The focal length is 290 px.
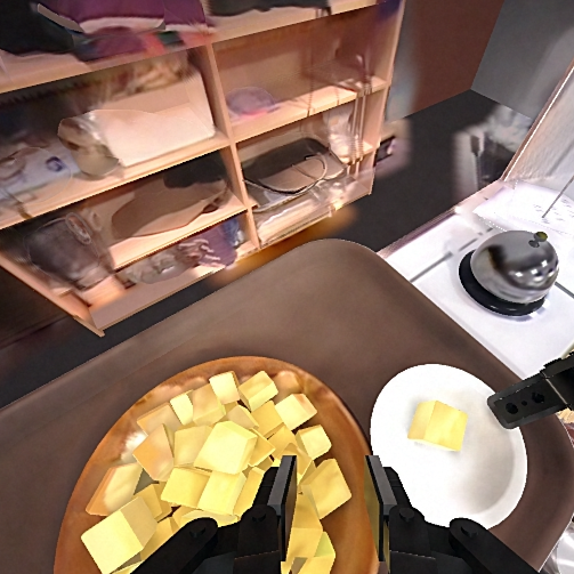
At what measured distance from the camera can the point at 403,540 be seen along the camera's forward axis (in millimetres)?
75

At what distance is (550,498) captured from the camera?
165 mm

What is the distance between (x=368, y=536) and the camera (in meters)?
0.153

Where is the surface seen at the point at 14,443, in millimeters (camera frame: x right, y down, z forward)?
(-201, 124, 237)

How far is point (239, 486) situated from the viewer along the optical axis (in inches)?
6.69

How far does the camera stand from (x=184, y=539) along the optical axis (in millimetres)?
85

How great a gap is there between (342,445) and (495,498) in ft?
0.314

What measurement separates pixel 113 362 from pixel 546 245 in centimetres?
40.3

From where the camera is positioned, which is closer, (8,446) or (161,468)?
(161,468)

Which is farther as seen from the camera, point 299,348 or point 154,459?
point 299,348

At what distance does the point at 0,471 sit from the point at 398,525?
0.286 metres

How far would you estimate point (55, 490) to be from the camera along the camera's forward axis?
0.214 m

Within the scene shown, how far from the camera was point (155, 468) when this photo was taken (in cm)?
17.8

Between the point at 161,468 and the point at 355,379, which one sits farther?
the point at 355,379

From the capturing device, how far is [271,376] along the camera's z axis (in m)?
0.225

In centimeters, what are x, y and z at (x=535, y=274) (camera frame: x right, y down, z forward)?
(23.2, -0.7, 24.0)

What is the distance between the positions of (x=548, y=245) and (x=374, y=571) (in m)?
0.303
